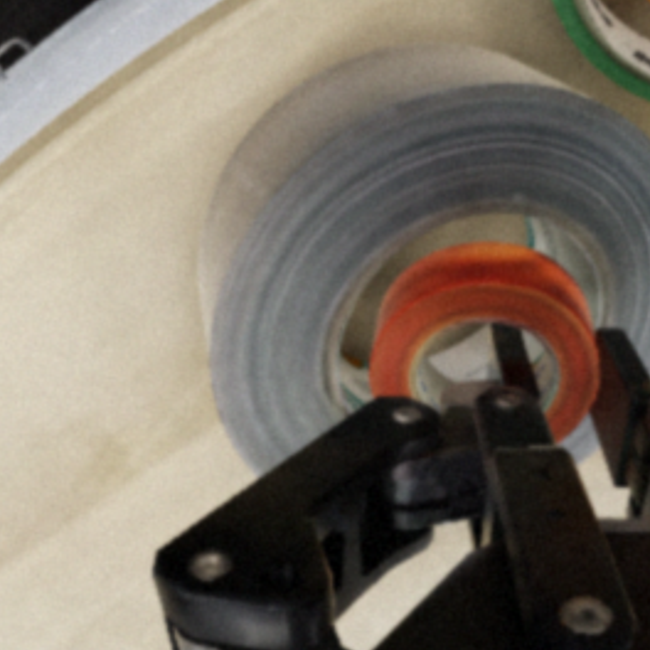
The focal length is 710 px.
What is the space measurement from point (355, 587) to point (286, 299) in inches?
2.84

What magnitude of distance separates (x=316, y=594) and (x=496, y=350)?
8.1cm

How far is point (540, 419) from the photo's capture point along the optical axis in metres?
0.115

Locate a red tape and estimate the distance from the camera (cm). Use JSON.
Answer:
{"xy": [508, 294], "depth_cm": 14.6}

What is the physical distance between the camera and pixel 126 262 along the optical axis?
203 millimetres

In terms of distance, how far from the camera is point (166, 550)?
8.9cm

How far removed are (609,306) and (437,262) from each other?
0.060 meters

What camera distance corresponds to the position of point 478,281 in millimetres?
146

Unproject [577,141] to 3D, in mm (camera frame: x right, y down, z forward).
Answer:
(58, -44, 156)

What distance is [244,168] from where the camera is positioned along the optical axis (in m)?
0.176

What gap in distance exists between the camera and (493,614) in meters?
0.080

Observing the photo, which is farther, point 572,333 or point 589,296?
point 589,296

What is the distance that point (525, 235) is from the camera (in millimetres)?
226

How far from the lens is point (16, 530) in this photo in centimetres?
24.9

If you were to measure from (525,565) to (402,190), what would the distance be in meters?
0.096

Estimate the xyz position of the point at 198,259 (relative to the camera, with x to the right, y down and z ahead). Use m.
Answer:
(-0.038, -0.019, 0.208)
